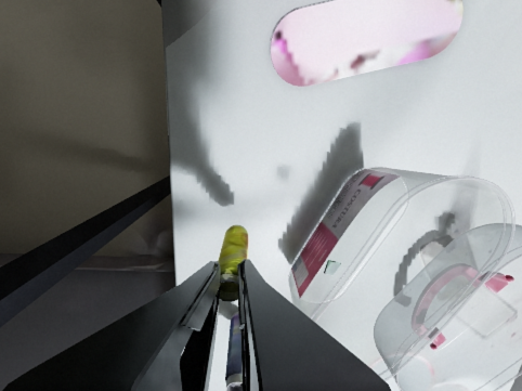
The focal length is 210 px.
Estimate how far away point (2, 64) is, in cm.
86.1
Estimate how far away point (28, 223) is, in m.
1.03
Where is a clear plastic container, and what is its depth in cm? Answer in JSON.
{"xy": [412, 247], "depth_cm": 15.8}
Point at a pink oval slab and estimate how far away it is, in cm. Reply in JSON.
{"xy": [378, 17], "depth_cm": 14.2}
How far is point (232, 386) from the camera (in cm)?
15.3
